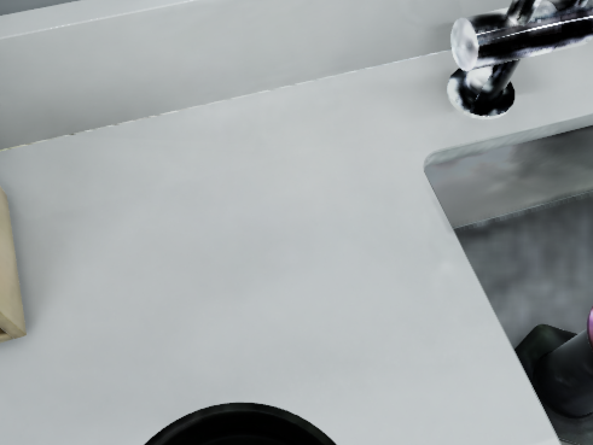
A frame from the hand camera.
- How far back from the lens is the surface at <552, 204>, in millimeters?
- That's 636 mm.
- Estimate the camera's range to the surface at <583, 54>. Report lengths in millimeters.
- Roughly 513 mm.
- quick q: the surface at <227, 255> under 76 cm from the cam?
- Yes.
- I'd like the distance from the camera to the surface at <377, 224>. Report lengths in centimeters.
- It's about 42.6 cm away.
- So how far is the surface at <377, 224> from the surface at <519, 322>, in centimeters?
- approx 23.3 cm
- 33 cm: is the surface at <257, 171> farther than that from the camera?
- Yes.
